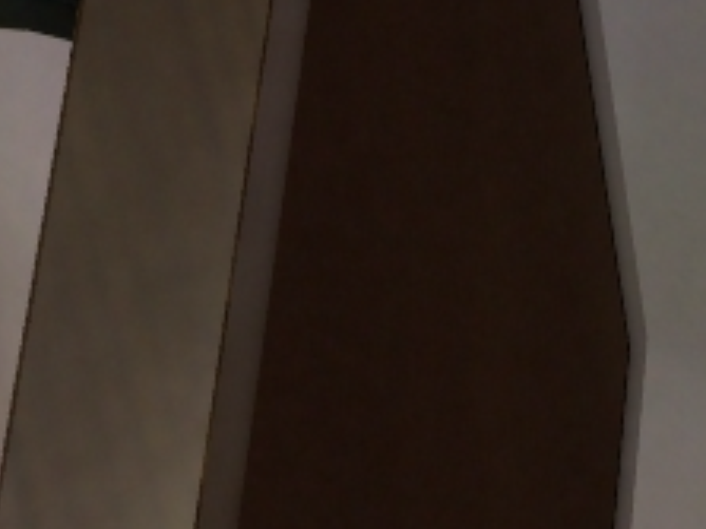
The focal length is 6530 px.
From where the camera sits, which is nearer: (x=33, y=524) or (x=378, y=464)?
(x=33, y=524)

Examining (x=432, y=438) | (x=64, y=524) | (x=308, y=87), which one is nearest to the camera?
(x=64, y=524)

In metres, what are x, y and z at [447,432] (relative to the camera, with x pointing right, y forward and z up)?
(0.010, 0.696, -0.018)

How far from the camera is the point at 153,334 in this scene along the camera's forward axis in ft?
1.852

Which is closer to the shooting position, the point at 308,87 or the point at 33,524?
the point at 33,524

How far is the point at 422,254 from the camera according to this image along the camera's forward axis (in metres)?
0.680

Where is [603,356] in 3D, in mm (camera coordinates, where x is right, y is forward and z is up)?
(32, 833, -12)

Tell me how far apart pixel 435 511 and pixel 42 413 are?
0.431 ft

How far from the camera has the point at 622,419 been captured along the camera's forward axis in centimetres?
85.2

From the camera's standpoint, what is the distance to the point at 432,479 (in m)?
0.684

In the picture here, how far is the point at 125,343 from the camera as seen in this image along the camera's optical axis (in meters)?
0.564

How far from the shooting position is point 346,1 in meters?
0.634

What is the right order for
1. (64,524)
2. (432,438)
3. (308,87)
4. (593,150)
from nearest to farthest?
(64,524), (308,87), (432,438), (593,150)

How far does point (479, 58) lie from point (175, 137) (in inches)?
5.85

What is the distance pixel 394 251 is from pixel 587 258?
159 millimetres

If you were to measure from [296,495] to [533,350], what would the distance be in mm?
169

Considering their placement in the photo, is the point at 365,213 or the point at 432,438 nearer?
the point at 365,213

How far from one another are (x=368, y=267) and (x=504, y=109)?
104 millimetres

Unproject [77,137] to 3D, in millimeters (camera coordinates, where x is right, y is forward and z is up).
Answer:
(-25, 582, 11)

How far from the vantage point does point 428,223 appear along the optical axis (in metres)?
0.685

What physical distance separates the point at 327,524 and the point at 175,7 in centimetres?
5.6

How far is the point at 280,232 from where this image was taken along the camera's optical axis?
1.948 feet

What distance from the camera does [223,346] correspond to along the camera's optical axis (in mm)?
563
